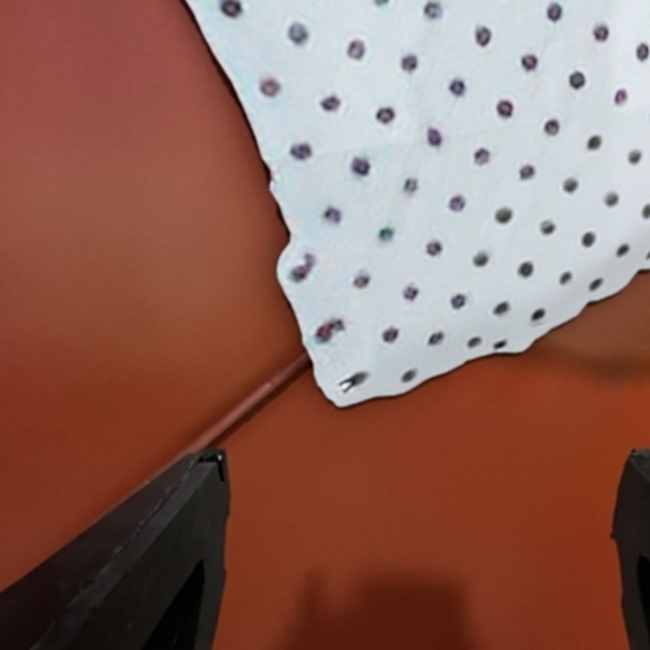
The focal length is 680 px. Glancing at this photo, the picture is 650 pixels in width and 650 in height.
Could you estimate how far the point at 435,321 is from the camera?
274 millimetres

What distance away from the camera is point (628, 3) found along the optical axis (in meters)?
0.238

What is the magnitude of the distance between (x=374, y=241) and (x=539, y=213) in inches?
2.80

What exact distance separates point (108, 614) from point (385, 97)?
20.2 cm

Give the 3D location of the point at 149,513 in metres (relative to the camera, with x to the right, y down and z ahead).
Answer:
(-0.018, 0.020, 0.080)

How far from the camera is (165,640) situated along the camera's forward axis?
8.8 centimetres

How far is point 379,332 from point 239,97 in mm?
103

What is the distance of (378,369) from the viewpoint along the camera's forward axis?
279mm

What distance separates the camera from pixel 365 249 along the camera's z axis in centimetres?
25.2

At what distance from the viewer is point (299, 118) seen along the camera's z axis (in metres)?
0.229

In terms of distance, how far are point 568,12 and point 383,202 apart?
10.0 centimetres

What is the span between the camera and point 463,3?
22.8 cm

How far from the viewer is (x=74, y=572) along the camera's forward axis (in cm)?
6.8

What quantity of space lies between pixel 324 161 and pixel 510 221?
81 millimetres

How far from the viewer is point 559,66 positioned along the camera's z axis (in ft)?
0.789

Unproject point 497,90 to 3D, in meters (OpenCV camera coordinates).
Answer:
(0.065, -0.088, 0.240)

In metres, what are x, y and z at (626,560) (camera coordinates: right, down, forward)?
(0.040, 0.031, 0.089)
